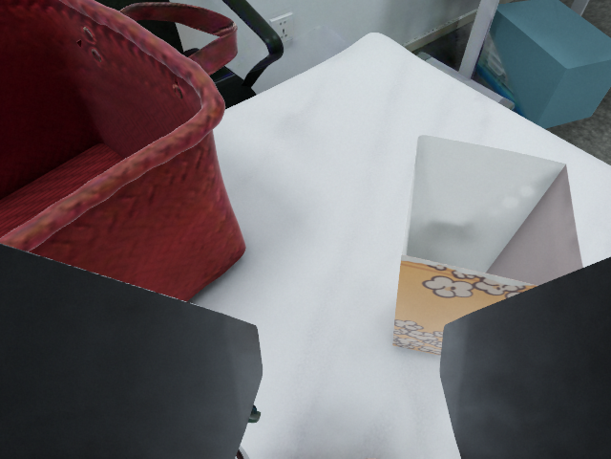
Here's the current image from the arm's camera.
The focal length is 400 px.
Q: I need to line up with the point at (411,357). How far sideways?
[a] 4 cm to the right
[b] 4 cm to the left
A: [a]
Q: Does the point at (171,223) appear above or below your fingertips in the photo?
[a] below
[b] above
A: [b]
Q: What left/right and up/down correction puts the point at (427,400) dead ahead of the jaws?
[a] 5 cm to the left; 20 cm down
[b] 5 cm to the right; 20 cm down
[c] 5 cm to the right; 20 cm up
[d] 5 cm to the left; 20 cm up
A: [b]
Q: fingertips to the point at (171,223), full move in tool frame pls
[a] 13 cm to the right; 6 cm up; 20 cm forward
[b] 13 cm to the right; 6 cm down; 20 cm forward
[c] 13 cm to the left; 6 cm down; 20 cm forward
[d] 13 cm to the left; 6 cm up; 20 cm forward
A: [c]
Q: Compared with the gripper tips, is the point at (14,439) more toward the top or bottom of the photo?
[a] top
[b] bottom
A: [b]
